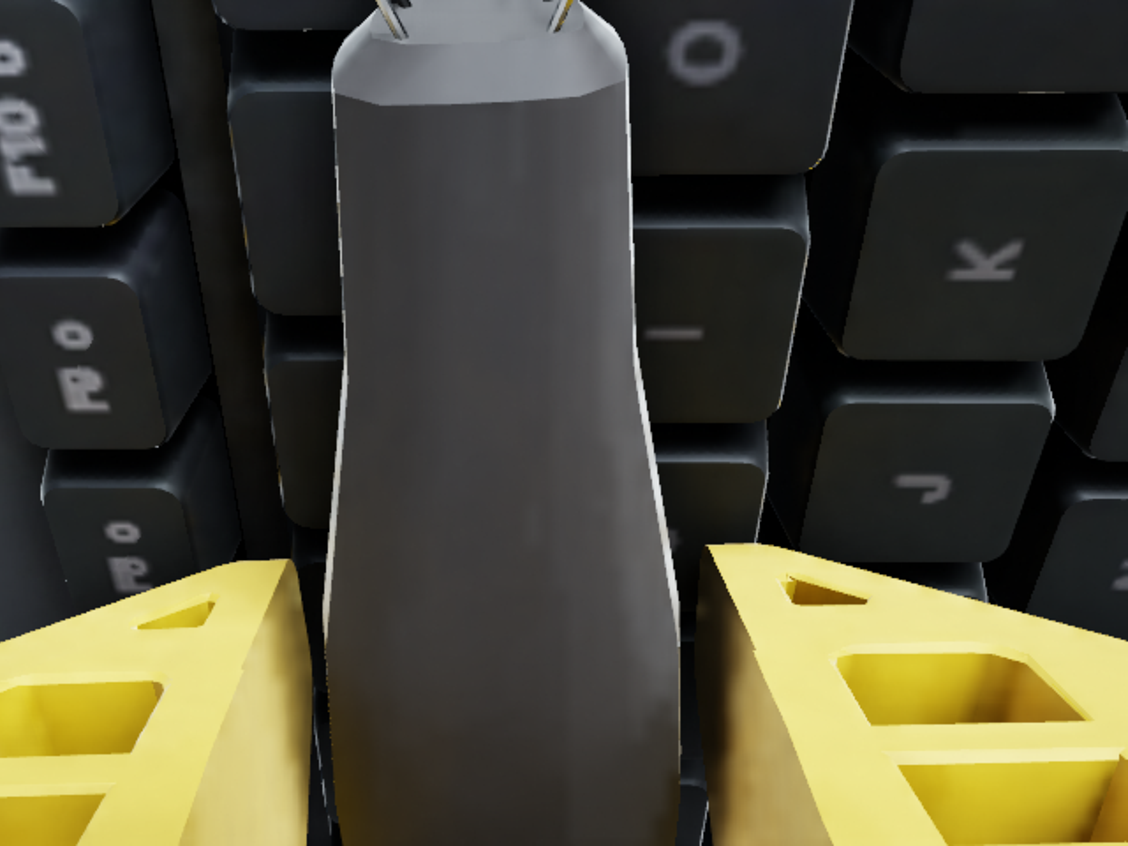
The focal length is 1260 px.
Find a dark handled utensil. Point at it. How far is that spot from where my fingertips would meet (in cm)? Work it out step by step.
Where the fingertips would meet: at (499, 593), depth ≈ 9.7 cm
Dark handled utensil: at (508, 208), depth ≈ 5.9 cm
Forward = object depth - fingertip depth = 5.9 - 9.7 = -3.8 cm
Right of the fingertips ≈ -0.1 cm
Down from the fingertips ≈ -2.3 cm
Distance = √(forward² + right² + down²) = √((-3.8)² + (-0.1)² + (-2.3)²) = 4.4 cm
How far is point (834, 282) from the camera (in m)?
0.084
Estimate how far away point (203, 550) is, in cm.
9.7
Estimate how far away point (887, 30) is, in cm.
7.3
